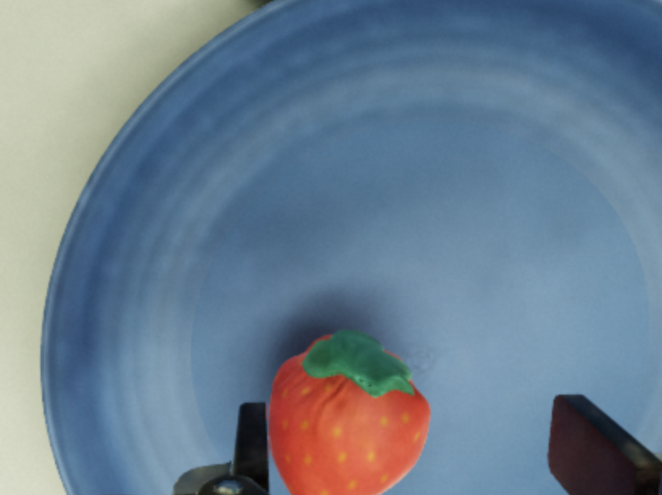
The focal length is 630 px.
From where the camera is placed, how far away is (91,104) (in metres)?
0.205

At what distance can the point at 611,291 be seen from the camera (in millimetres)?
231

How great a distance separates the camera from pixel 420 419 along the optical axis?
184 millimetres

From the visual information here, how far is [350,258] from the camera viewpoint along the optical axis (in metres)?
0.218

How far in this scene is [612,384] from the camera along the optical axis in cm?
23.8

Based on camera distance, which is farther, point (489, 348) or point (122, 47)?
point (489, 348)

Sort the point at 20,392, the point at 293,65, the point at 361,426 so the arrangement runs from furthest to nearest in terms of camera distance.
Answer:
the point at 20,392, the point at 293,65, the point at 361,426

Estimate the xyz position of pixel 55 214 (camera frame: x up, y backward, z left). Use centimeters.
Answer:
(1.1, -21.0, 9.4)

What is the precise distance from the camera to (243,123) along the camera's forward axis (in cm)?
20.3

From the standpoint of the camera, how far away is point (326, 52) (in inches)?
7.84

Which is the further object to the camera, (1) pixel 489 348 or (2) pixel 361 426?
(1) pixel 489 348

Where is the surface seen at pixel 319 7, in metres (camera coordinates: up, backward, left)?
(0.064, -0.176, 0.004)

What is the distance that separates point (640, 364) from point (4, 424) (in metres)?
0.236

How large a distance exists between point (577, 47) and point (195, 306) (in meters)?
0.146

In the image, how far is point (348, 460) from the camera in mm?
178

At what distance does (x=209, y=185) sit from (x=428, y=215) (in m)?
0.074

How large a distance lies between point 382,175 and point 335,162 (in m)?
0.016
